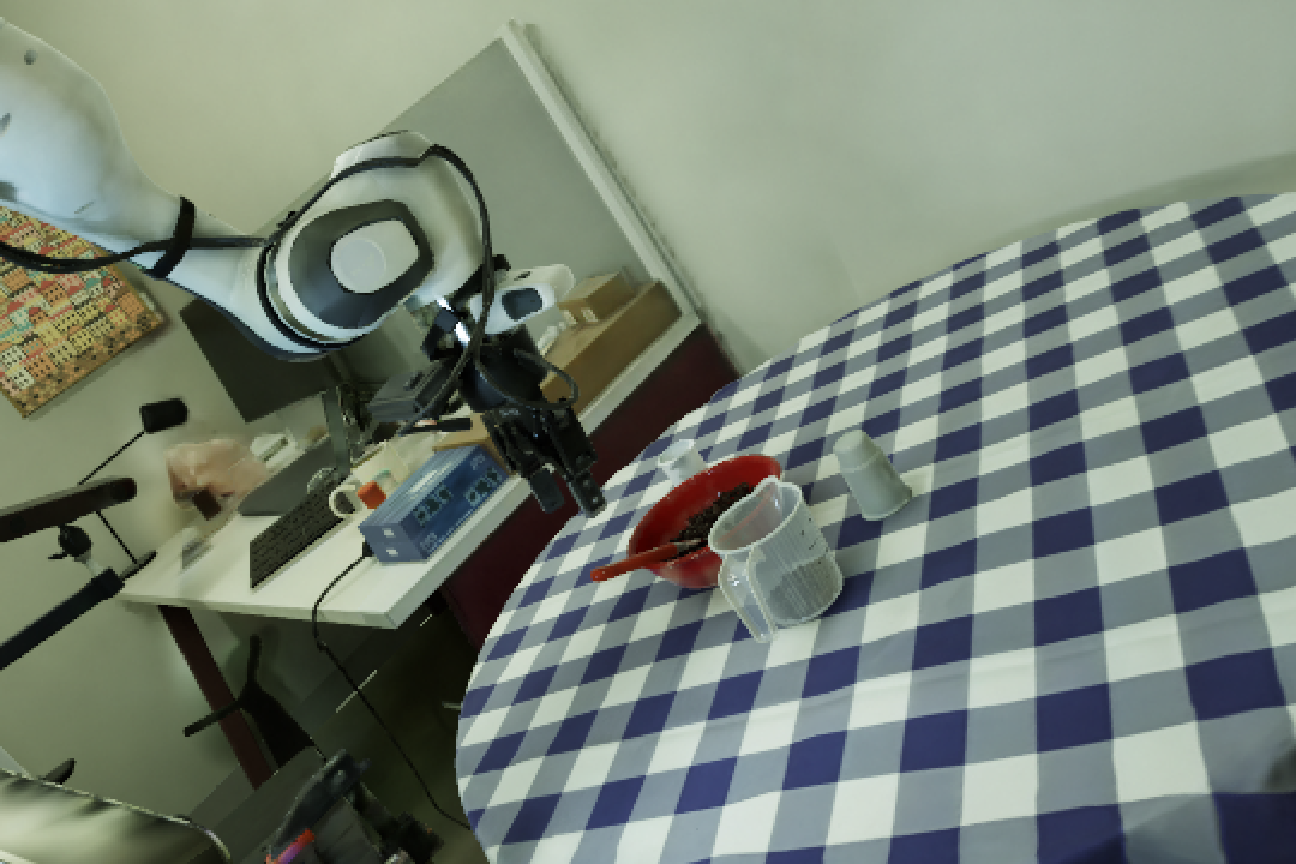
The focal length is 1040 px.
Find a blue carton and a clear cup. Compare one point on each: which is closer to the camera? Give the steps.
Blue carton: pixel (392, 524), depth ~ 150.5 cm
Clear cup: pixel (790, 560), depth ~ 77.8 cm
Comparison: 77.8 < 150.5
Answer: clear cup
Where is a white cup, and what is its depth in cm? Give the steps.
Location: (872, 469)
Edge pixels: (853, 432), (892, 515)
Apparent size = sqrt((892 - 853)**2 + (515 - 432)**2) = 92 px
Real size ~ 7.6 cm
Distance = focal length * real size / apparent size = 1040 * 7.6 / 92 = 85.9 cm
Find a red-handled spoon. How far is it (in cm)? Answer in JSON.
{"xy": [673, 548], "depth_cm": 93.1}
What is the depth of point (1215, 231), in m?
0.94
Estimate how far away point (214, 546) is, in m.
2.55
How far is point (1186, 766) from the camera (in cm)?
50.9
